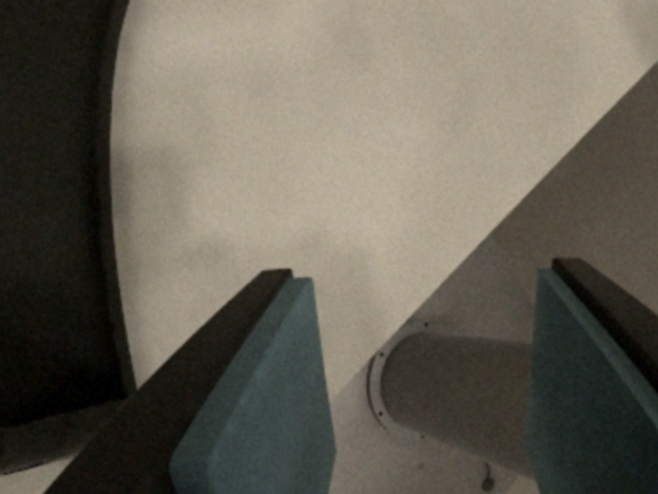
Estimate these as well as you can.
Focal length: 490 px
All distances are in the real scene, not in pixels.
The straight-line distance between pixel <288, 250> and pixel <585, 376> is 130 mm.
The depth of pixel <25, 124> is 133 mm.
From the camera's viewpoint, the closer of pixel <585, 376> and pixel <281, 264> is pixel <585, 376>.
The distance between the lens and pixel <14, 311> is 128 mm.
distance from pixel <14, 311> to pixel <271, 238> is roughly 86 mm
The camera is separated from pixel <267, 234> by 162 mm.
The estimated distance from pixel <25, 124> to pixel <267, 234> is 90 mm.
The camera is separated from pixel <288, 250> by 164 mm.
